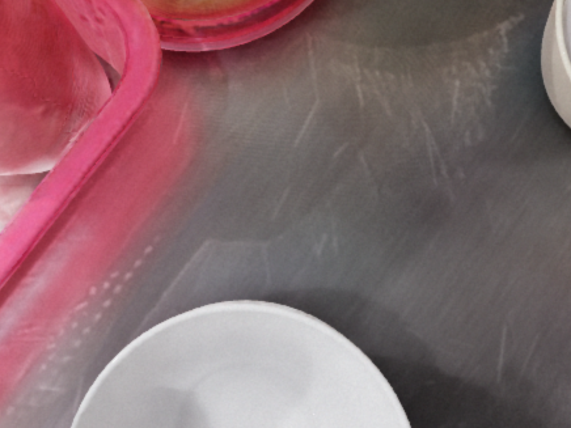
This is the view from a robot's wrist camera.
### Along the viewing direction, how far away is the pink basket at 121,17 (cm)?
18.5 centimeters

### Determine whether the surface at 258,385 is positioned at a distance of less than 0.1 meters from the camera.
No

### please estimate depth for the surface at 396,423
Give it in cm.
15.9 centimeters

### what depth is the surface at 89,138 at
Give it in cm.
18.1 centimeters

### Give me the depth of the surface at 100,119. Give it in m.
0.182 meters

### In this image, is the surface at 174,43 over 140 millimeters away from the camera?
Yes

